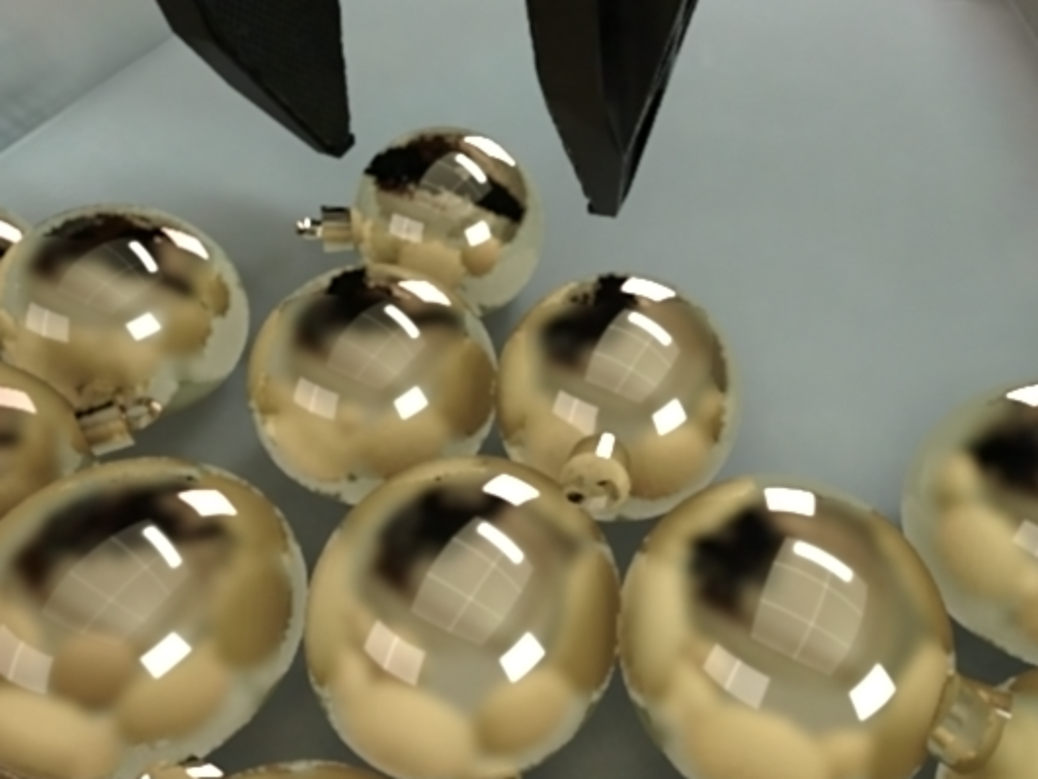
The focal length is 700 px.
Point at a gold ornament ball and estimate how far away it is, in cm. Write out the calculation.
Location: (438, 174)
Edges: (361, 174), (542, 251)
Span in pixels = √((542 − 361)² + (251 − 174)²) = 197 px
Real span ≈ 3.0 cm
Depth = focal length × real span / span in pixels = 700 × 3.0 / 197 = 10.7 cm
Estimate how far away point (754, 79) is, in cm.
18.0
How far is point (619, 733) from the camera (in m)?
0.078
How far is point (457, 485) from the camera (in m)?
0.064
